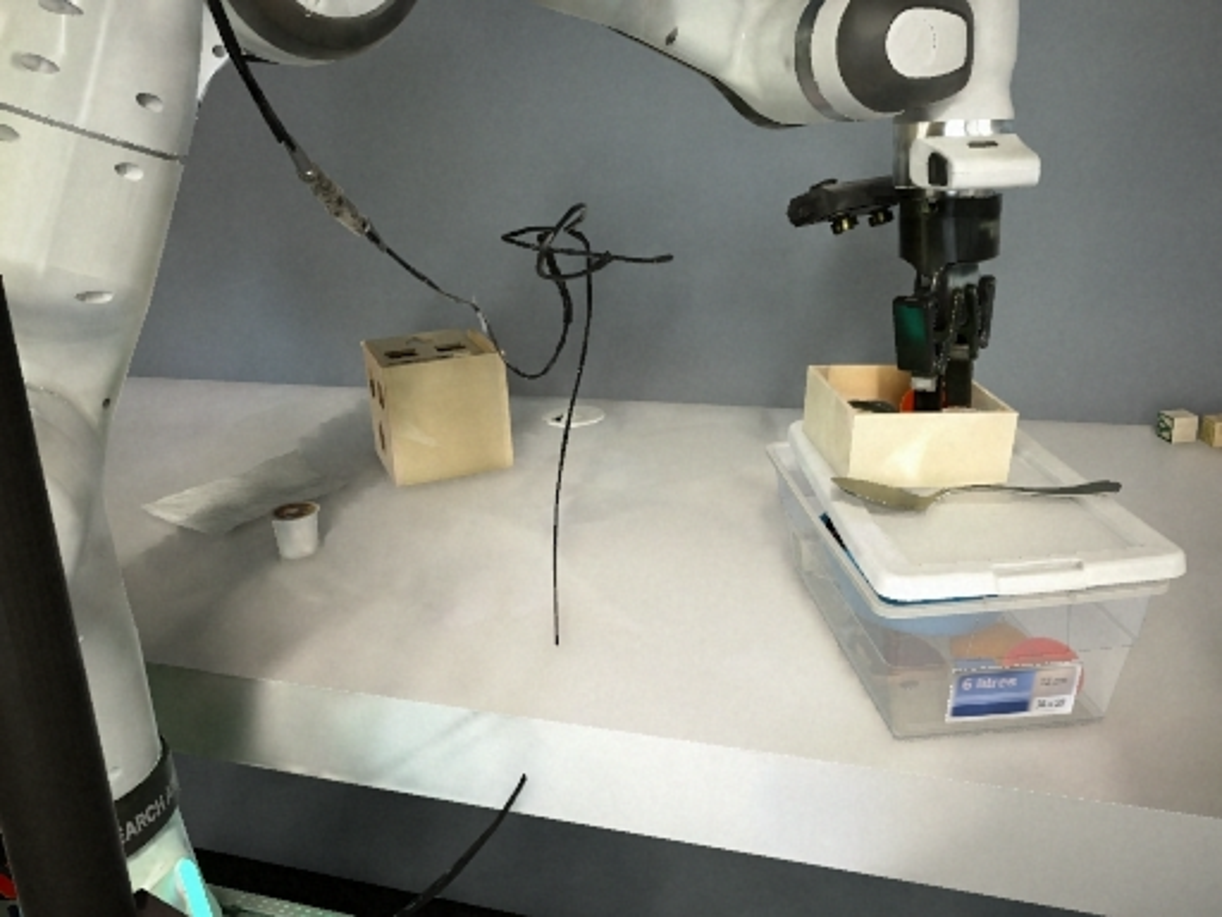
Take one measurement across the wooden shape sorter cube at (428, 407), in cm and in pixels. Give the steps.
Real size ≈ 16.8 cm
Edge pixels: (372, 415), (508, 397)
Size in the image = √((508 - 372)² + (415 - 397)²) = 137 px
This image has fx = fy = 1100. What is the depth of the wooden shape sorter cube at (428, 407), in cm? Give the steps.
Distance from the camera = focal length × real size / size in the image = 1100 × 16.8 / 137 = 134.9 cm
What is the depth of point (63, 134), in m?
0.527
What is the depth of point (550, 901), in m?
1.906
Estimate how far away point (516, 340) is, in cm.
155.6
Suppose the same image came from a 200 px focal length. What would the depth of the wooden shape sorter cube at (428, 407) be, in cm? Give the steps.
Distance from the camera = focal length × real size / size in the image = 200 × 16.8 / 137 = 24.5 cm
